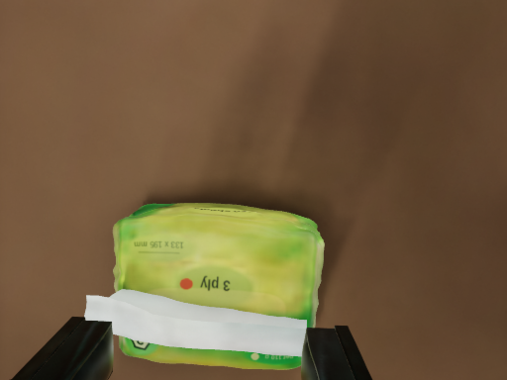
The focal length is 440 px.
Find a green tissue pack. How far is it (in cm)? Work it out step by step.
Position in the image: (206, 239)
Edge pixels: (113, 235), (320, 274)
Size in pixels = √((320 − 113)² + (274 − 235)²) = 211 px
True size ≈ 13.6 cm
Depth = focal length × true size / size in pixels = 440 × 13.6 / 211 = 28.4 cm
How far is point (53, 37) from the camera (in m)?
0.31
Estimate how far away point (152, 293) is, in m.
0.28
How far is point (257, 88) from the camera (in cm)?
31.2
